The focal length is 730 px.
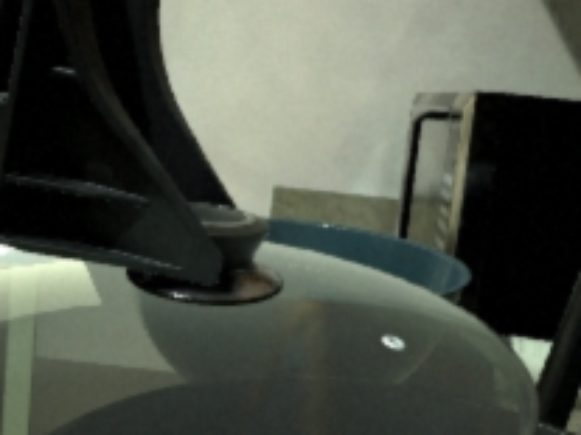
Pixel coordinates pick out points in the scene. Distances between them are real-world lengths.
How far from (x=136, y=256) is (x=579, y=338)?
0.325m

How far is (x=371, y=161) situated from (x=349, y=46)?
0.624 ft

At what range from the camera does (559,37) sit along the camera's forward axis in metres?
1.160

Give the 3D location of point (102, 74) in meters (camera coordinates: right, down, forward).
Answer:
(-0.064, -0.049, 0.253)

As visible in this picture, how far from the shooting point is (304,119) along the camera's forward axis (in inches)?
47.21

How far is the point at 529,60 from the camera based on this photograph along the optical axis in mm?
1168

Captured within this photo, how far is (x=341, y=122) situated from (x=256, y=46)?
18.4cm

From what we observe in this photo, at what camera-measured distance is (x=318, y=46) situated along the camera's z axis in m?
1.179

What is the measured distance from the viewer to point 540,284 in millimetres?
708

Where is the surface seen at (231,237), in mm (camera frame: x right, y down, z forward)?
(-21, 7, 268)

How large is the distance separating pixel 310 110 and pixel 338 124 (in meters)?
0.051

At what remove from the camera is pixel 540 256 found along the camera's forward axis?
70.4 centimetres

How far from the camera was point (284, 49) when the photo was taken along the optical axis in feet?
3.878

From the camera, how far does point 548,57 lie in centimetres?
116.6
